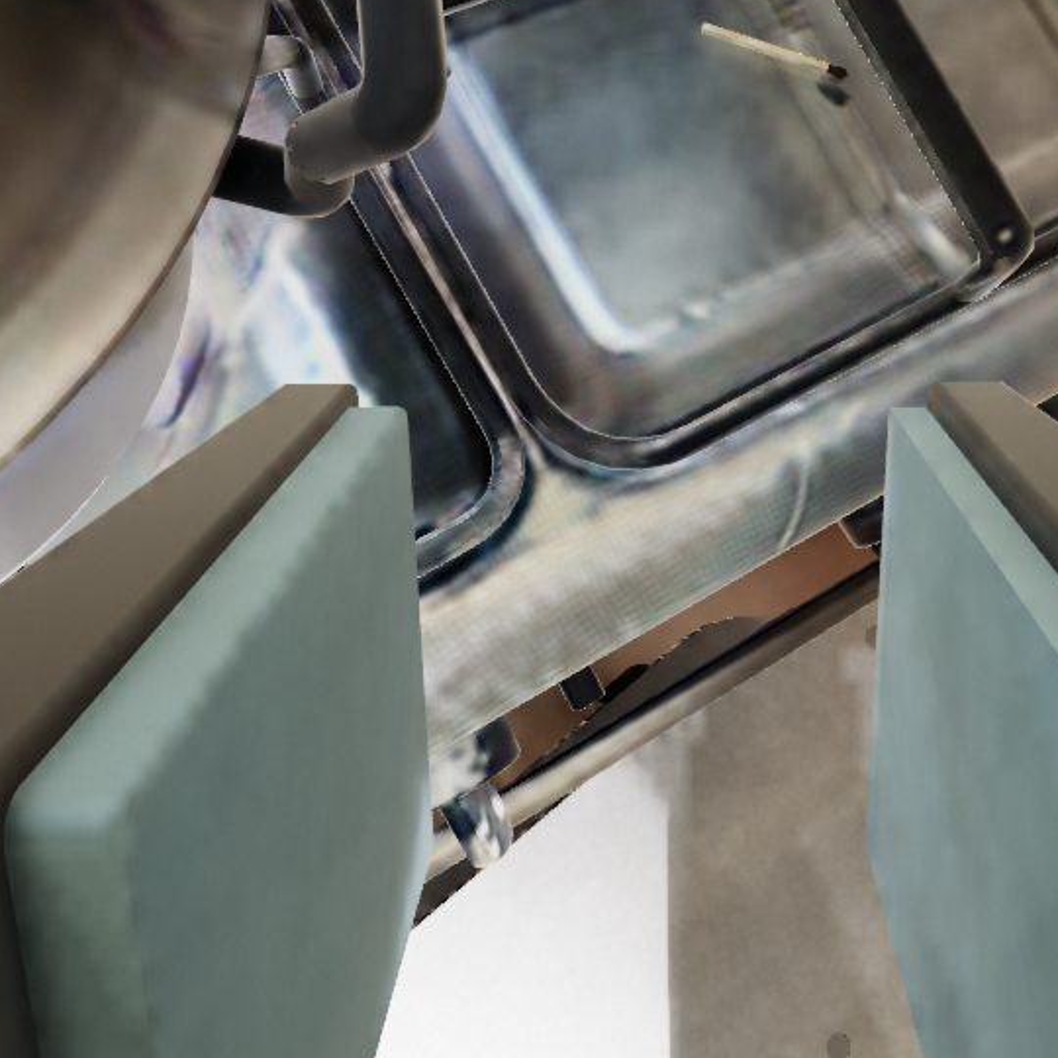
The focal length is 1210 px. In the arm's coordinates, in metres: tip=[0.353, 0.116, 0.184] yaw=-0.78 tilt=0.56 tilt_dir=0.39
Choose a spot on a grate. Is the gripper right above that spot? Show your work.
Grate: at (972, 191)
Going straight down, the gripper lands at: (433, 680)
Gap right in the picture ~ 0.117 m
Gap up in the picture ~ 0.110 m
Picture right, in the arm's axes = (cos(yaw), sin(yaw)) = (cos(-0.78), sin(-0.78)) = (0.711, -0.703)
Picture up, in the arm's axes = (-sin(yaw), cos(yaw)) = (0.703, 0.711)
Move = gap right * picture right + gap up * picture up = 0.117 * (0.711, -0.703) + 0.110 * (0.703, 0.711) = (0.161, -0.004) m
New position = tip + move = (0.353, 0.116) + (0.161, -0.004) = (0.514, 0.112) m
Distance to move = sqrt(0.161**2 + (-0.004)**2) = 0.161 m
Lined up (within 0.02 m)? 0.161 >= 0.02, so no
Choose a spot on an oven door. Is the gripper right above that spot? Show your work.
Oven door: at (827, 606)
Going straight down, the gripper lands at: (433, 680)
Gap right in the picture ~ 0.150 m
Gap up in the picture ~ 0.029 m
Picture right, in the arm's axes = (cos(yaw), sin(yaw)) = (cos(-0.78), sin(-0.78)) = (0.711, -0.703)
Picture up, in the arm's axes = (-sin(yaw), cos(yaw)) = (0.703, 0.711)
Move = gap right * picture right + gap up * picture up = 0.150 * (0.711, -0.703) + 0.029 * (0.703, 0.711) = (0.127, -0.085) m
New position = tip + move = (0.353, 0.116) + (0.127, -0.085) = (0.480, 0.031) m
Distance to move = sqrt(0.127**2 + (-0.085)**2) = 0.153 m
Lined up (within 0.02 m)? 0.153 >= 0.02, so no
